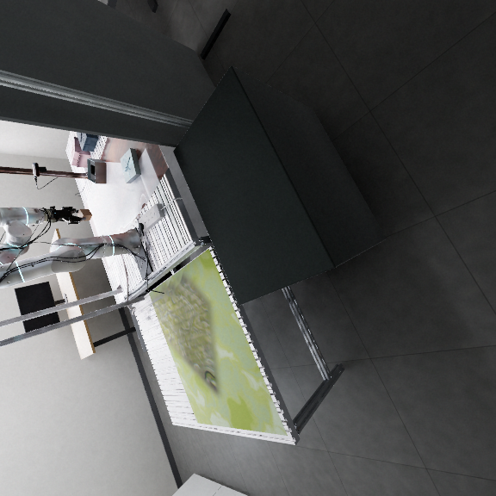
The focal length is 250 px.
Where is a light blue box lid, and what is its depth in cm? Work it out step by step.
Position in the image: (128, 163)
Edge pixels: (127, 151), (133, 180)
Apparent size = sqrt((133 - 127)^2 + (180 - 151)^2) = 30 px
Real size ≈ 16.0 cm
Distance = focal length * real size / apparent size = 250 * 16.0 / 30 = 133.3 cm
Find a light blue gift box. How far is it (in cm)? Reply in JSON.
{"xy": [100, 170], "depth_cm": 168.2}
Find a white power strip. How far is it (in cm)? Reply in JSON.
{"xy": [146, 220], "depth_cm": 137.4}
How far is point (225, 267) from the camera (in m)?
1.132
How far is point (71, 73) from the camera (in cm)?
107.9
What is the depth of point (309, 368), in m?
1.721
